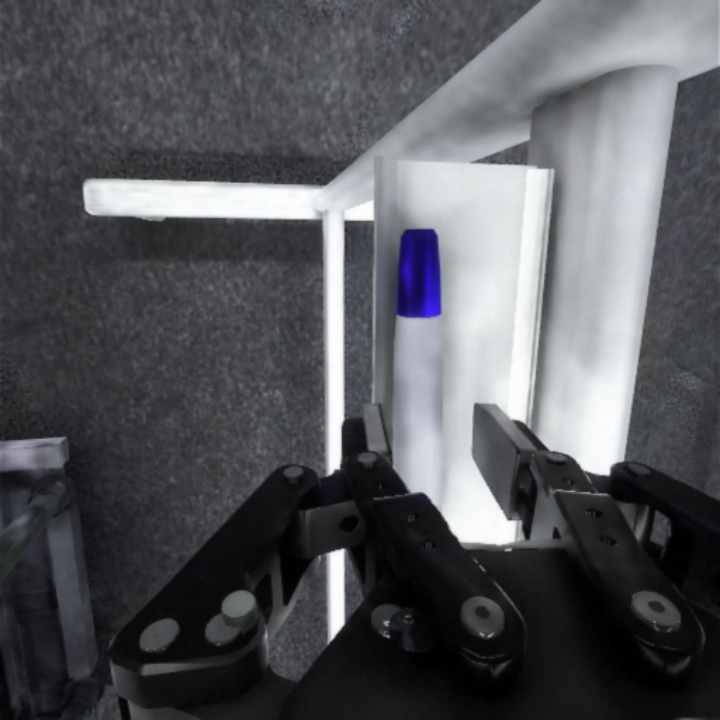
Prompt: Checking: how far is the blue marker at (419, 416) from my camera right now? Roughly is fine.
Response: approx. 17 cm

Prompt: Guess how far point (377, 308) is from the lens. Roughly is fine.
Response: approx. 16 cm

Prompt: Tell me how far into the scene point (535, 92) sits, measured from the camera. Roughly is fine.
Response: approx. 17 cm

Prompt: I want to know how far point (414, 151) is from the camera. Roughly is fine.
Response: approx. 30 cm

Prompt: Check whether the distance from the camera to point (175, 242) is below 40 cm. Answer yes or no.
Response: no

